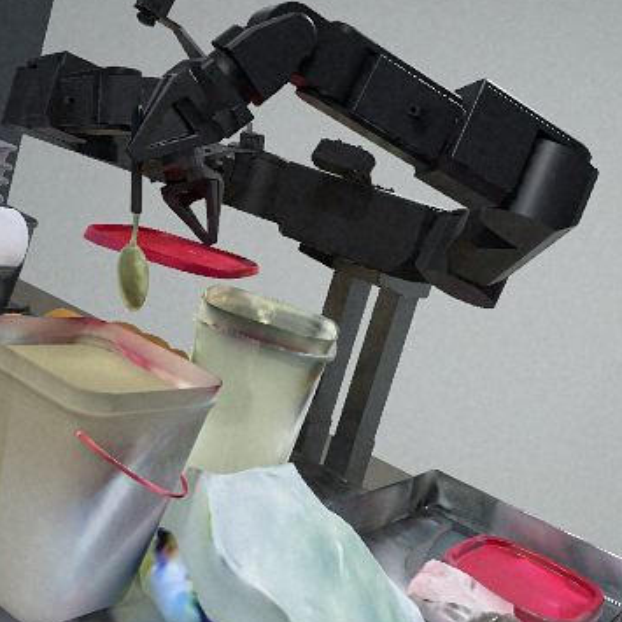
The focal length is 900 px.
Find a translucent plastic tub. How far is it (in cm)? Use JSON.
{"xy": [84, 459], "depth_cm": 66.1}
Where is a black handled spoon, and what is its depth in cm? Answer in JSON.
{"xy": [134, 270], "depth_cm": 81.8}
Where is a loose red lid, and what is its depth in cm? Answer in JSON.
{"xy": [207, 258], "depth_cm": 105.8}
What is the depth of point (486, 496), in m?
1.19
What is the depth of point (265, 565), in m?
0.71
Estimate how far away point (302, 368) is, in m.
1.03
